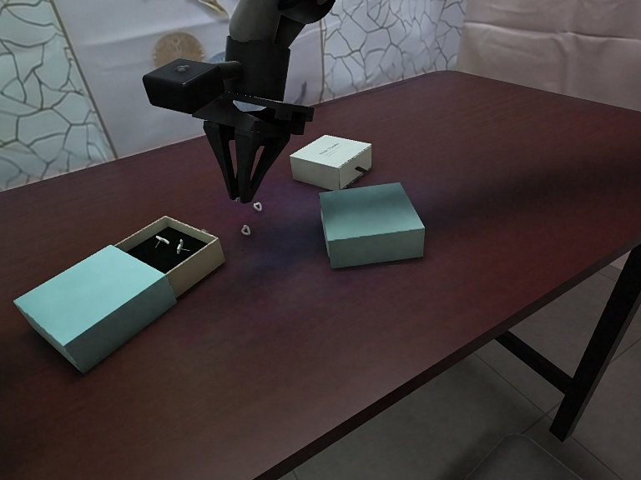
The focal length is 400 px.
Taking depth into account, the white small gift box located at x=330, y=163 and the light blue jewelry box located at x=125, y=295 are 28.2 centimetres apart.
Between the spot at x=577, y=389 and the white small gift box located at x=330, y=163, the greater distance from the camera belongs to the spot at x=577, y=389.
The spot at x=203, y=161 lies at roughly 63.8 centimetres from the camera.
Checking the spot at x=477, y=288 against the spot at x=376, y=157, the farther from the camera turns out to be the spot at x=376, y=157.
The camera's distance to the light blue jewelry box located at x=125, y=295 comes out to 33.8 centimetres.
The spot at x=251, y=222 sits 47.7 centimetres from the camera.
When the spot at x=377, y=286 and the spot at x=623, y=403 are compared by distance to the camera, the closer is the spot at x=377, y=286.
